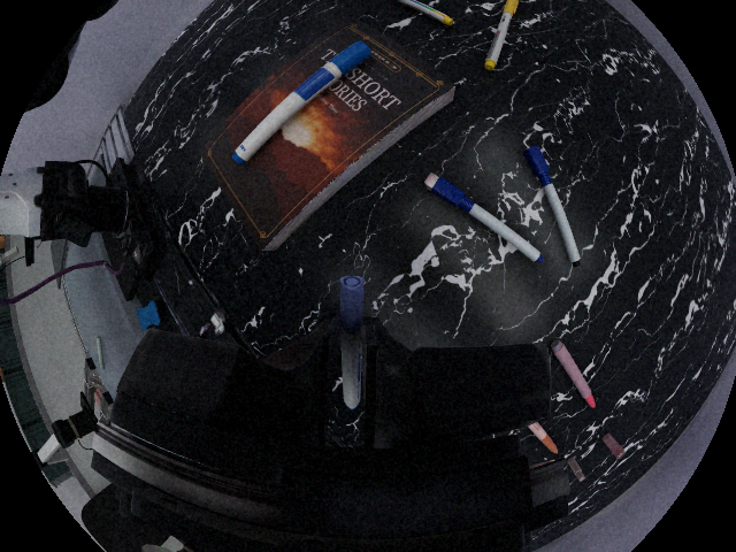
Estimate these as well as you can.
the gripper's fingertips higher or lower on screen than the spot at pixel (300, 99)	lower
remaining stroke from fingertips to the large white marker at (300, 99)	136 mm
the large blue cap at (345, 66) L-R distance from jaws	11 mm left
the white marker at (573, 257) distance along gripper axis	50 mm
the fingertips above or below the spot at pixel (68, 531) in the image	above
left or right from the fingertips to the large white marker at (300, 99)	left
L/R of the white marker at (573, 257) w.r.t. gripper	right
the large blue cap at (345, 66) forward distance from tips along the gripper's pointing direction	150 mm
